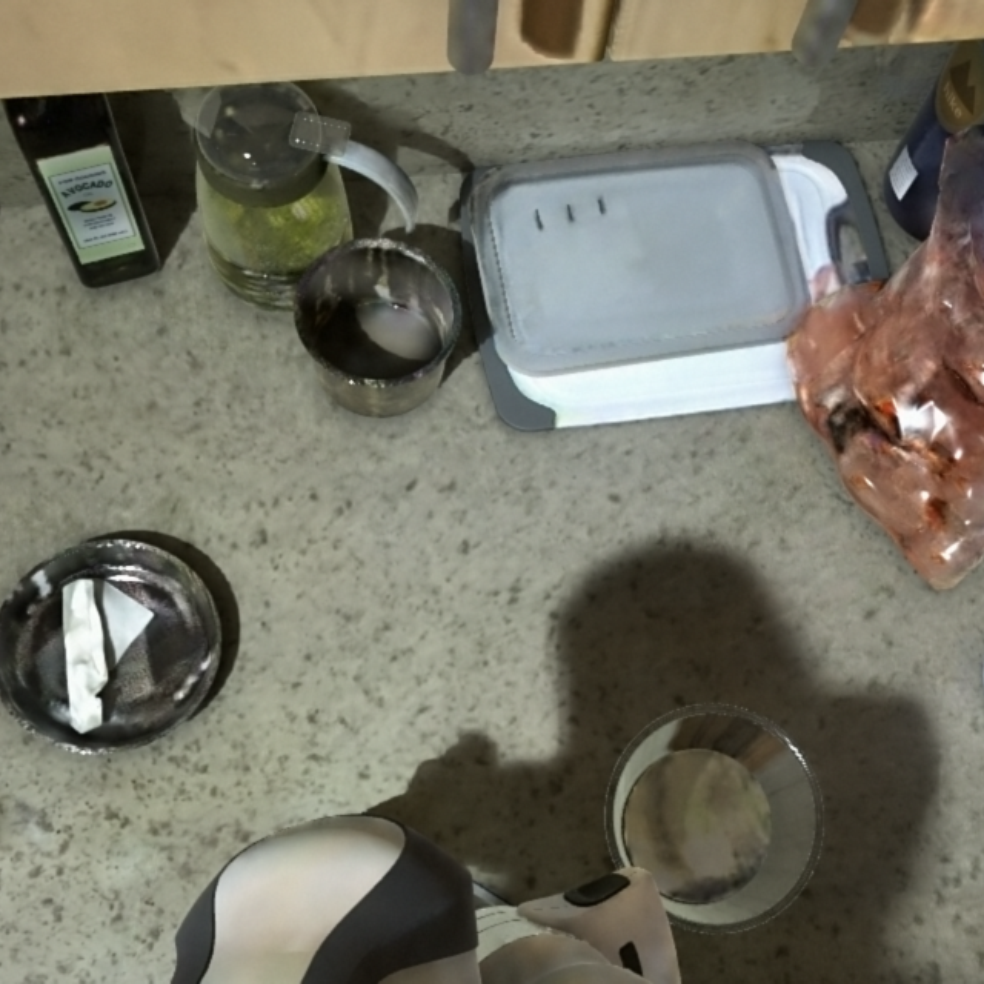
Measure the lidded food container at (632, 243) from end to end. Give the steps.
Real size: about 23.1 cm
Edges: (481, 277), (794, 232)
Apparent size = sqrt((794 - 481)^2 + (277 - 232)^2) = 316 px
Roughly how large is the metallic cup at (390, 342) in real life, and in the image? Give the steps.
Real size: about 11.9 cm
Edges: (347, 241), (418, 406)
Apparent size = sqrt((418 - 347)^2 + (406 - 241)^2) = 180 px
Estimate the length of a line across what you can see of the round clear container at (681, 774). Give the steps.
Real size: about 13.4 cm
Edges: (636, 736), (796, 896)
Apparent size = sqrt((796 - 636)^2 + (896 - 736)^2) = 226 px
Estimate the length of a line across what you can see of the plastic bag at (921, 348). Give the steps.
Real size: about 27.3 cm
Edges: (875, 521), (981, 124)
Apparent size = sqrt((981 - 875)^2 + (521 - 124)^2) = 411 px
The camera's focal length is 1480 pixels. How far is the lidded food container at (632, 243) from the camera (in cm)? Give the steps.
Distance = focal length * real size / apparent size = 1480 * 23.1 / 316 = 108.2 cm
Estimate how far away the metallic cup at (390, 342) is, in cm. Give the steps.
Distance = focal length * real size / apparent size = 1480 * 11.9 / 180 = 97.8 cm
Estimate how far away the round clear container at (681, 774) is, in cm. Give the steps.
Distance = focal length * real size / apparent size = 1480 * 13.4 / 226 = 87.8 cm
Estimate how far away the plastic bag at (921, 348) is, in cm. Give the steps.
Distance = focal length * real size / apparent size = 1480 * 27.3 / 411 = 98.3 cm
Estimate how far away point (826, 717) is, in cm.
99.2
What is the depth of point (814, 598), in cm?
101.7
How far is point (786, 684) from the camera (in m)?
0.994
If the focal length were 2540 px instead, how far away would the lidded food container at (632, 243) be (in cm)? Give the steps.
Distance = focal length * real size / apparent size = 2540 * 23.1 / 316 = 185.7 cm
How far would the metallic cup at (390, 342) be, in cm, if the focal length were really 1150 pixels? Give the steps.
Distance = focal length * real size / apparent size = 1150 * 11.9 / 180 = 76.0 cm
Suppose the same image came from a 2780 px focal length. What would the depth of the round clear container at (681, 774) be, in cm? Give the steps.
Distance = focal length * real size / apparent size = 2780 * 13.4 / 226 = 164.8 cm
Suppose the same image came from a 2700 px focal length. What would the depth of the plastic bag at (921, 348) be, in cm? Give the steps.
Distance = focal length * real size / apparent size = 2700 * 27.3 / 411 = 179.3 cm
